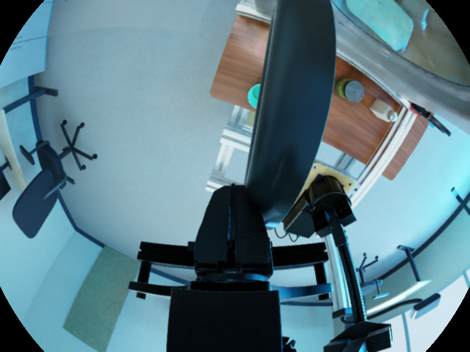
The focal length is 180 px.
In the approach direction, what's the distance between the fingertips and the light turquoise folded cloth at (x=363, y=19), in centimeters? About 19.7cm.
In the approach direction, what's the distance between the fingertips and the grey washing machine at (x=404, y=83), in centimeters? About 17.3cm.
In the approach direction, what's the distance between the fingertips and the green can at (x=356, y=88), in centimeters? About 23.9cm.
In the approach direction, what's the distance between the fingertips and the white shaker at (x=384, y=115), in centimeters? About 22.2cm.
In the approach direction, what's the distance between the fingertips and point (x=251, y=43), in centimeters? About 33.6cm.
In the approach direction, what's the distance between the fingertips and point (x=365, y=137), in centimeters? About 26.4cm.
